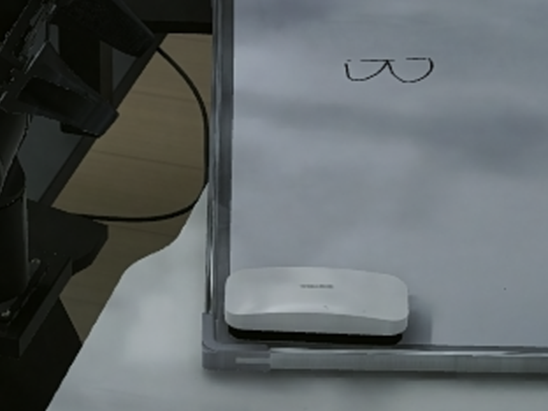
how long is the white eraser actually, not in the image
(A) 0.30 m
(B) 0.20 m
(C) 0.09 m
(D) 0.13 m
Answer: D
